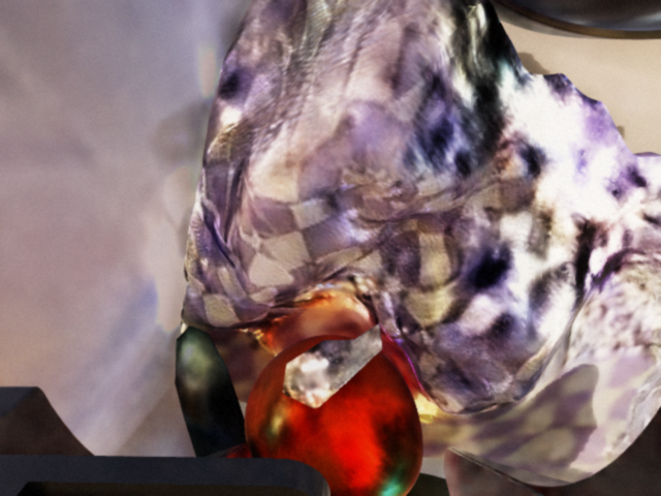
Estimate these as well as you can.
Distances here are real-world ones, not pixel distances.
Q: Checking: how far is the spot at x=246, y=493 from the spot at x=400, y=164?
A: 91 mm
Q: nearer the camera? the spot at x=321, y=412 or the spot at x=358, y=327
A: the spot at x=321, y=412
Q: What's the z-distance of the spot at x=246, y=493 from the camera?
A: 38 mm
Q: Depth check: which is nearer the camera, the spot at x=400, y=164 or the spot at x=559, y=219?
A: the spot at x=400, y=164
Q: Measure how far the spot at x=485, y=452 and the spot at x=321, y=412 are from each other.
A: 100 mm
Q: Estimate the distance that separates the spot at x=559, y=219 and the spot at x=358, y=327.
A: 92 mm
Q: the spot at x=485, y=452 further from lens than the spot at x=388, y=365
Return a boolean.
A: true
